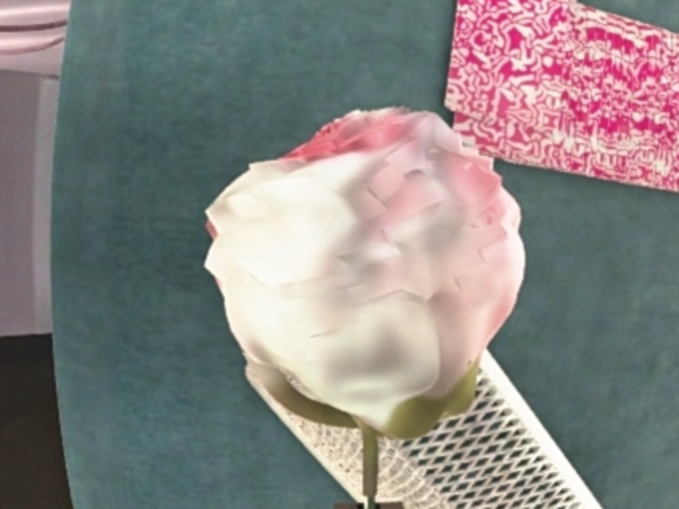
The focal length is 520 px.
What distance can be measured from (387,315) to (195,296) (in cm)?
20.3

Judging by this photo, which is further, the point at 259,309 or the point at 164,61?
the point at 164,61

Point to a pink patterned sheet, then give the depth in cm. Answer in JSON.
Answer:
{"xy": [503, 12], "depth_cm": 22.7}

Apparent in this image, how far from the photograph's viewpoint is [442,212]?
6.9 cm

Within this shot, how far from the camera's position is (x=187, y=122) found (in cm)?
24.3

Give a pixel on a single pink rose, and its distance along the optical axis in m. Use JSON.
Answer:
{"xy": [336, 281], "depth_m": 0.066}

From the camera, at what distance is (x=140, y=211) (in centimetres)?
25.0

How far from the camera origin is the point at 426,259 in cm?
6.9

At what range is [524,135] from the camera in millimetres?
238

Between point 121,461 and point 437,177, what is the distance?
0.279 m

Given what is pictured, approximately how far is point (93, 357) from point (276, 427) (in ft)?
0.347

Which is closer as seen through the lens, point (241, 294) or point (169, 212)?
point (241, 294)

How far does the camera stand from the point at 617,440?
26.9 cm

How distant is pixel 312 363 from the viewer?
68 mm

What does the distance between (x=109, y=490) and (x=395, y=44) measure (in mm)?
299

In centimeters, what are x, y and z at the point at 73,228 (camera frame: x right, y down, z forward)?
(-14.0, -1.0, 25.2)

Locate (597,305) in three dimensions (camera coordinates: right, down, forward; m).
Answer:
(0.137, 0.031, 0.256)

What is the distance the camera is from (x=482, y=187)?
0.071 m

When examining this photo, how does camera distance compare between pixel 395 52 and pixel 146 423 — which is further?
pixel 146 423
